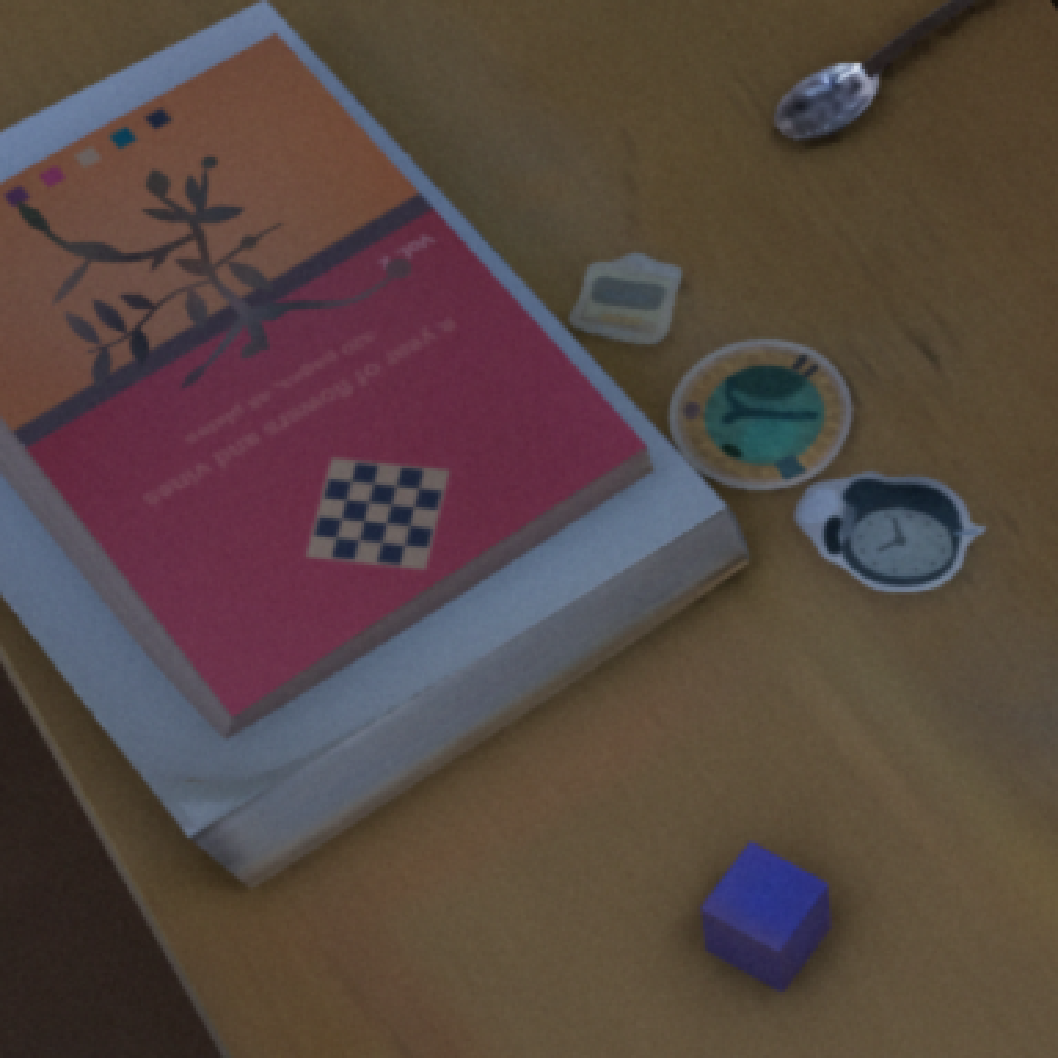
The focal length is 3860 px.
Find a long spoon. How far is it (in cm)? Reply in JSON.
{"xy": [827, 111], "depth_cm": 138.4}
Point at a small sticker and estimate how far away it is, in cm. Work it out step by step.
Pixel: (615, 293)
Opposite edges: (584, 285), (671, 307)
Size in the image = √((671 − 584)² + (307 − 285)²) = 90 px
Actual size ≈ 3.2 cm
Distance from the camera = focal length × actual size ÷ size in the image = 3860 × 3.2 ÷ 90 = 137.2 cm
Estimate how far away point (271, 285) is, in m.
1.286
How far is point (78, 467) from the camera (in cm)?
125.0
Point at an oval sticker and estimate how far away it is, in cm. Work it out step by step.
Pixel: (792, 389)
Opposite edges: (670, 414), (851, 414)
Size in the image = 851 − 670 = 181 px
Actual size ≈ 6.2 cm
Distance from the camera = focal length × actual size ÷ size in the image = 3860 × 6.2 ÷ 181 = 132.2 cm
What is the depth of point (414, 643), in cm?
123.5
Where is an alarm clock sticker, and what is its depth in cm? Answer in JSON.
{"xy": [888, 555], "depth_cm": 128.9}
